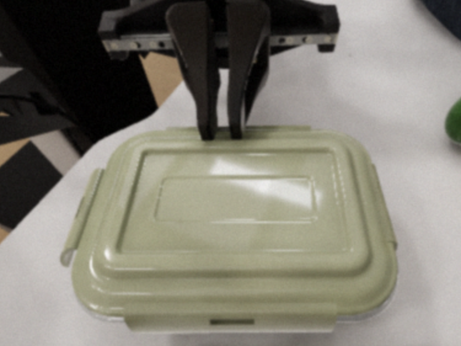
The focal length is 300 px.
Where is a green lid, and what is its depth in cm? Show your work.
Location: (309, 233)
Edges: (68, 230), (393, 227)
Apparent size = √((393 - 68)² + (230 - 227)²) = 325 px
Real size ≈ 14.8 cm
Depth = focal length · real size / apparent size = 300 · 14.8 / 325 = 13.7 cm
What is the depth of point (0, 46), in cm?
38.9
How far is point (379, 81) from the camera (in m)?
0.280
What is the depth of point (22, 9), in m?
0.344
